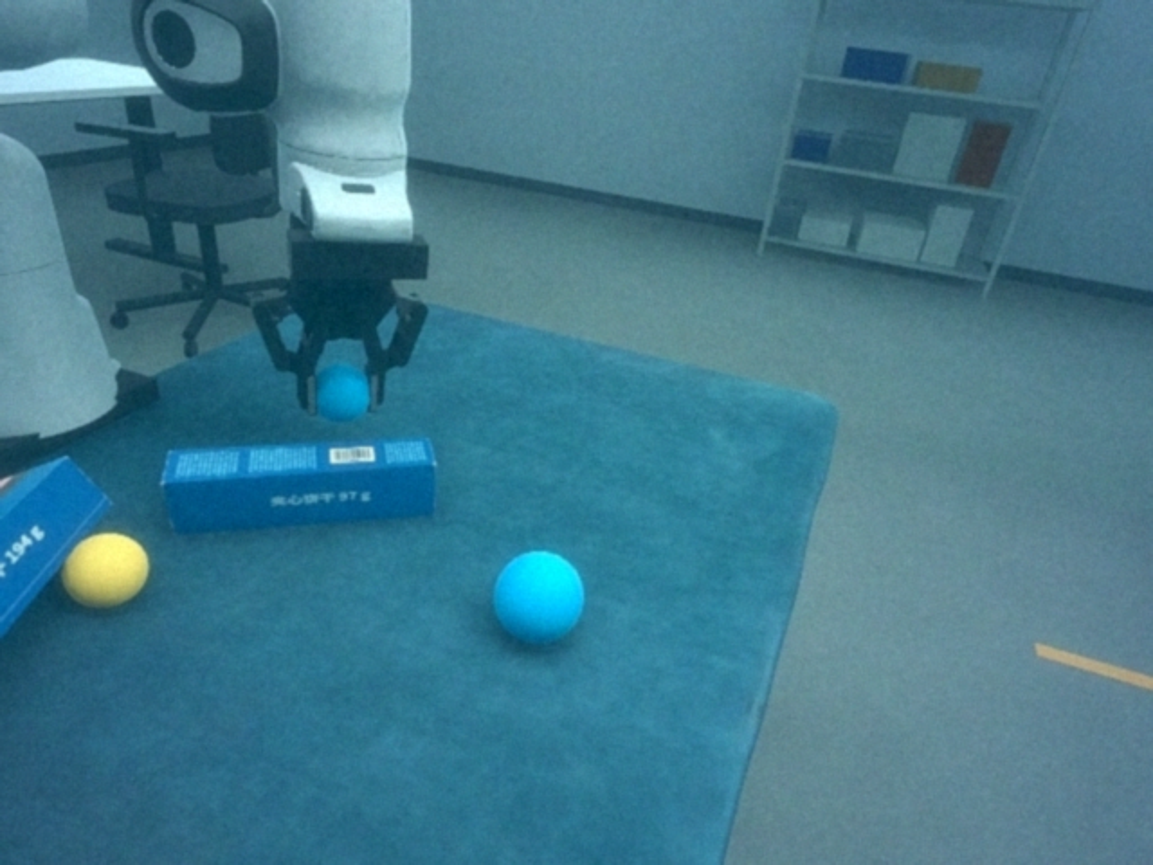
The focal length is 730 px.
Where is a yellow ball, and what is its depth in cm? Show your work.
Location: (85, 573)
Edge pixels: (104, 533), (104, 607)
Size in pixels = 607 − 533 = 74 px
Actual size ≈ 4.9 cm
Depth = focal length × actual size / size in pixels = 730 × 4.9 / 74 = 48.3 cm
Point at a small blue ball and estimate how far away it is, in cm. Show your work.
Location: (334, 400)
Edge pixels: (341, 364), (344, 423)
Size in pixels = √((344 − 341)² + (423 − 364)²) = 59 px
Actual size ≈ 4.9 cm
Depth = focal length × actual size / size in pixels = 730 × 4.9 / 59 = 60.6 cm
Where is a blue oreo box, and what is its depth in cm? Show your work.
Location: (399, 471)
Edge pixels: (164, 493), (435, 472)
Size in pixels = √((435 − 164)² + (493 − 472)²) = 272 px
Actual size ≈ 20.1 cm
Depth = focal length × actual size / size in pixels = 730 × 20.1 / 272 = 53.9 cm
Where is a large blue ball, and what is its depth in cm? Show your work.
Location: (525, 591)
Edge pixels: (506, 629), (571, 565)
Size in pixels = √((571 − 506)² + (629 − 565)²) = 91 px
Actual size ≈ 6.1 cm
Depth = focal length × actual size / size in pixels = 730 × 6.1 / 91 = 48.9 cm
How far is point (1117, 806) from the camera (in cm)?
128.6
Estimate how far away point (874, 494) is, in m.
2.10
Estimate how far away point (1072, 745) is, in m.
1.39
